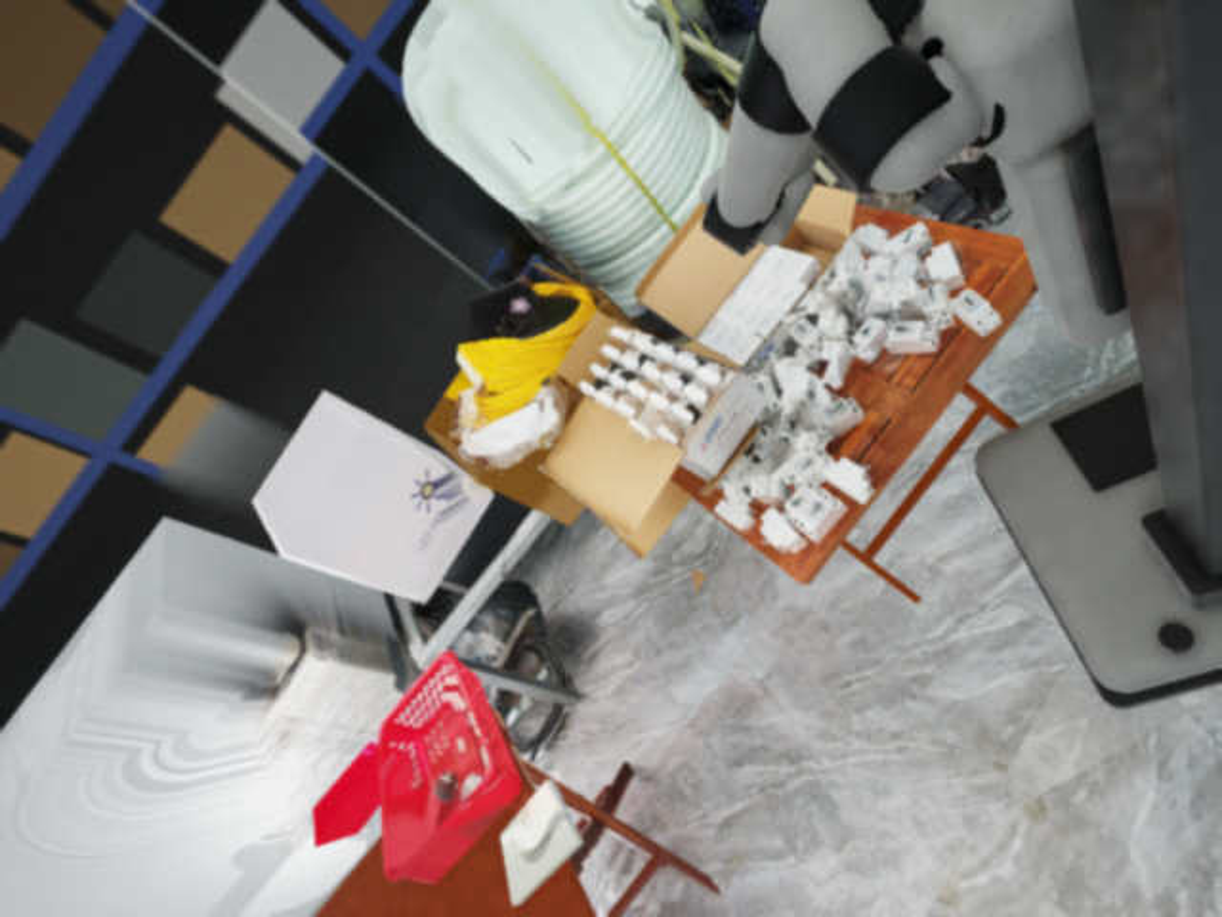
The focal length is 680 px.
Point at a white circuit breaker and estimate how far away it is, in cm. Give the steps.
Location: (967, 310)
Endpoints: (958, 297), (995, 328)
Apparent span = sqrt((995 - 958)^2 + (328 - 297)^2) = 48 px
Real span: about 6.9 cm
Distance from the camera = focal length * real span / apparent span = 680 * 6.9 / 48 = 97.8 cm
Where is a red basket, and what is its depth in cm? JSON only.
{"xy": [442, 770], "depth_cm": 128.8}
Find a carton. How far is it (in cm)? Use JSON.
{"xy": [592, 457], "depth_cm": 115.9}
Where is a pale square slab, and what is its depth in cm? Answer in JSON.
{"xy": [533, 854], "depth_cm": 110.5}
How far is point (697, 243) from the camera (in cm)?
131.8
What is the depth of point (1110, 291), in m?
0.634
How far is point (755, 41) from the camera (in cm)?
57.1
